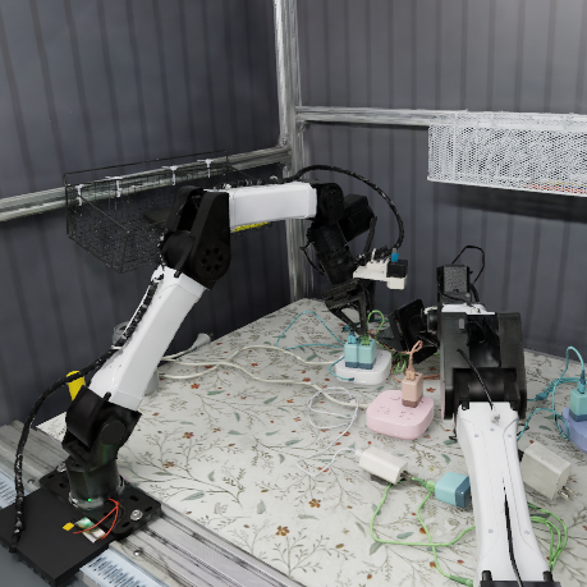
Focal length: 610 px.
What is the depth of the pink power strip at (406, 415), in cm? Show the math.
Actual size ≈ 10.6 cm
Endpoints: (367, 407), (430, 421)
Size in pixels = √((430 - 367)² + (421 - 407)²) = 65 px
Distance = focal length · actual size / size in pixels = 610 · 10.6 / 65 = 99.5 cm
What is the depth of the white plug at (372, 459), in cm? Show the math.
Actual size ≈ 9.9 cm
Endpoints: (350, 449), (411, 478)
Size in pixels = √((411 - 350)² + (478 - 449)²) = 68 px
Distance = focal length · actual size / size in pixels = 610 · 9.9 / 68 = 88.8 cm
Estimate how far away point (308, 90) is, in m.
1.41
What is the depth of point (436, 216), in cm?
132.7
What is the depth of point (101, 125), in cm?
108.3
